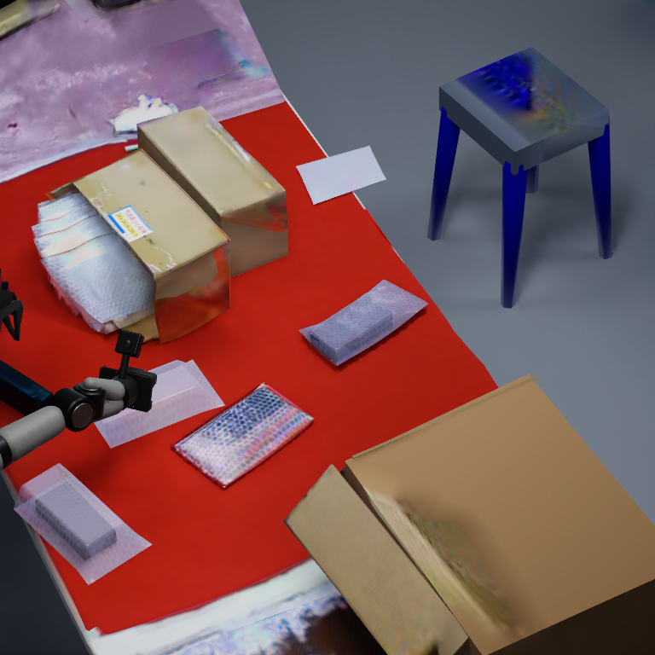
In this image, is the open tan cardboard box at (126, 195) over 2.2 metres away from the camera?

Yes.

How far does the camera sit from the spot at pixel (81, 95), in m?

5.24 metres.

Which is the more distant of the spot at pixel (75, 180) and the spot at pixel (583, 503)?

The spot at pixel (75, 180).

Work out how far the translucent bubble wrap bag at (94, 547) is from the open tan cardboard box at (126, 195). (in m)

0.80 metres.

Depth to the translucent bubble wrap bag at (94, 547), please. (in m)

4.27 metres.

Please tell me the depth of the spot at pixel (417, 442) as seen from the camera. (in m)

4.11 metres.

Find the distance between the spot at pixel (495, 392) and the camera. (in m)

4.19 metres.

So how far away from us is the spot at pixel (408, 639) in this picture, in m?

3.89 metres.

